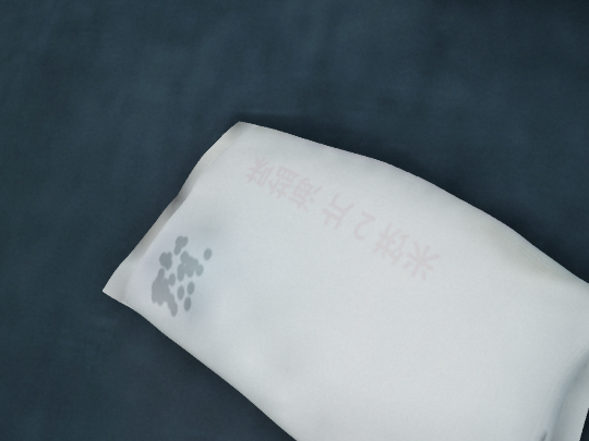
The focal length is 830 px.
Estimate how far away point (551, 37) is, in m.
0.312
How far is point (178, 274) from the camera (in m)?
0.297
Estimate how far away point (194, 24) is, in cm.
37.3
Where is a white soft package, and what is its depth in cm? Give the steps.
Pixel: (310, 252)
Opposite edges: (292, 437), (453, 196)
Apparent size = sqrt((453 - 292)^2 + (437 - 196)^2) = 290 px
Real size ≈ 9.5 cm
Depth = focal length * real size / apparent size = 830 * 9.5 / 290 = 27.2 cm
